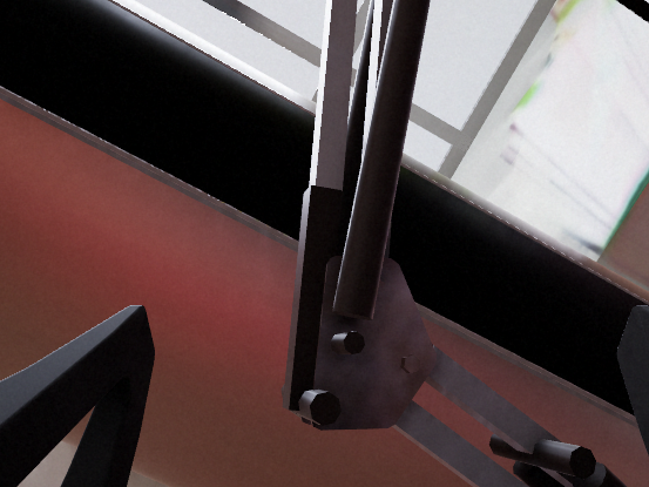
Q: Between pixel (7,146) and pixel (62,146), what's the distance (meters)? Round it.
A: Close to 0.03 m.
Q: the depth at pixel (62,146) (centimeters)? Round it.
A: 35 cm from the camera.
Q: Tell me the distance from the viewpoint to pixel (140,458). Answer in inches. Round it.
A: The camera is 17 in from pixel (140,458).
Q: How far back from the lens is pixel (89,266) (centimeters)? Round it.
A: The camera is 36 cm from pixel (89,266).
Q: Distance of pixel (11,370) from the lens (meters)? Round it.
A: Pixel (11,370) sits about 0.38 m away.
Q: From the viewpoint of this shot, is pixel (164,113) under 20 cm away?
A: Nope.
